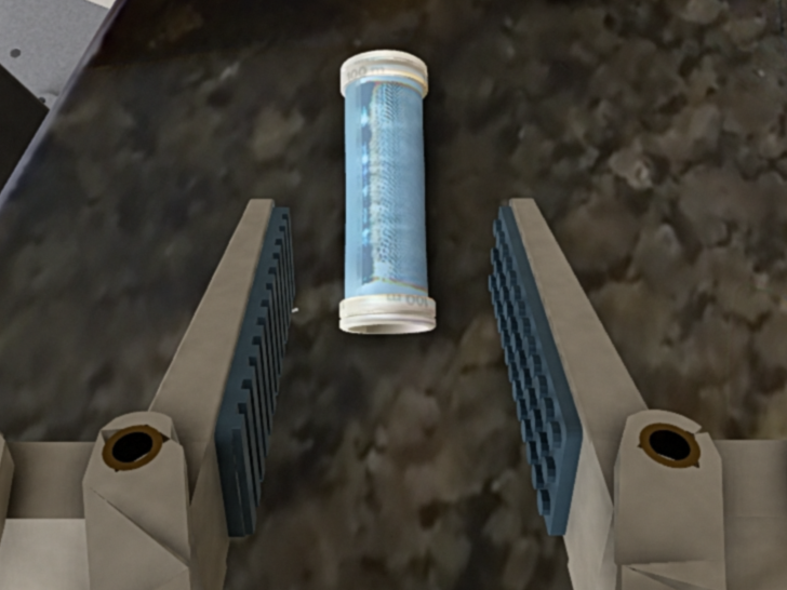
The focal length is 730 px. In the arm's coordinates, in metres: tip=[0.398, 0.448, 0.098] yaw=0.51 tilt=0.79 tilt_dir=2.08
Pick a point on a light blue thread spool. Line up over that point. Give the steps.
Light blue thread spool: pixel (386, 276)
Going straight down, the gripper lands at: (390, 263)
Offset right in the picture ≈ 0.000 m
Offset up in the picture ≈ -0.002 m
Picture right, in the arm's axes = (cos(yaw), sin(yaw)) = (cos(0.51), sin(0.51)) = (0.873, 0.488)
Picture up, in the arm's axes = (-sin(yaw), cos(yaw)) = (-0.488, 0.873)
Move = offset right · picture right + offset up · picture up = 0.000 · (0.873, 0.488) + (-0.002) · (-0.488, 0.873) = (0.001, -0.002) m
Goal = tip + move = (0.398, 0.448) + (0.001, -0.002) = (0.399, 0.446) m
Distance to move = √(0.001² + (-0.002)²) = 0.002 m
Lined up before moving (within 0.02 m)? 0.002 < 0.02, so yes
